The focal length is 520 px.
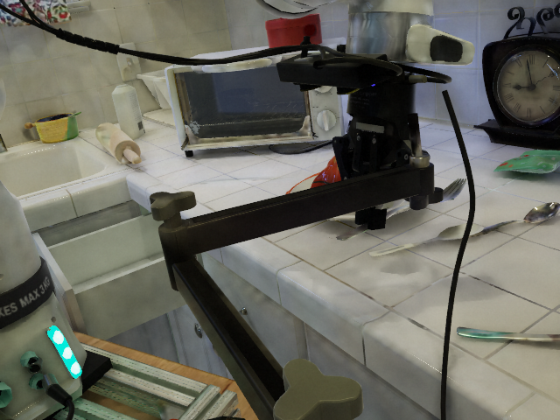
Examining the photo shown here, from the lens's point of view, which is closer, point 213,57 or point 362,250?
point 362,250

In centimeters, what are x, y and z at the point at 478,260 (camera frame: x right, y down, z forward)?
(22.9, 5.8, 59.7)

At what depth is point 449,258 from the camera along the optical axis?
0.609m

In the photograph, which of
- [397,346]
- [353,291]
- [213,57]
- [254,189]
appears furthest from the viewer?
[213,57]

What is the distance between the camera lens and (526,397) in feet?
1.314

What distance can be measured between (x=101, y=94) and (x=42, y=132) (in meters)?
0.238

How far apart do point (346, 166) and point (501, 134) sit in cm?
48.1

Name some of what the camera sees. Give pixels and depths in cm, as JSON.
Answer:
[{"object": "green packet", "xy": [533, 161], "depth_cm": 78.8}, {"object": "black clock", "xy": [528, 86], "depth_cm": 88.3}, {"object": "metal utensil", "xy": [555, 337], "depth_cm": 44.4}, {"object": "white bottle", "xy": [127, 110], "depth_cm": 138.6}, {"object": "metal fork", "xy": [448, 195], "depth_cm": 65.4}]

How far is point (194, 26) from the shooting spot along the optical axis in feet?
5.713

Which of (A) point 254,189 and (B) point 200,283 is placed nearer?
(B) point 200,283

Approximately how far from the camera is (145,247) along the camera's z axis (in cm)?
113.0

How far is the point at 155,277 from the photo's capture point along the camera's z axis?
2.963ft

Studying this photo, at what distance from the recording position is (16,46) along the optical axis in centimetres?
147.3

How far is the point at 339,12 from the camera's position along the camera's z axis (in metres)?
1.315

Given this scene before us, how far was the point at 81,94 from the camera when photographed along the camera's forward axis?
1.600m

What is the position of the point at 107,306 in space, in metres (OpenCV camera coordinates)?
(-0.290, 0.162, 0.867)

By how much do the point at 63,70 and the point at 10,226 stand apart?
45.89 inches

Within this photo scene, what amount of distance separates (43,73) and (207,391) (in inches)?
50.51
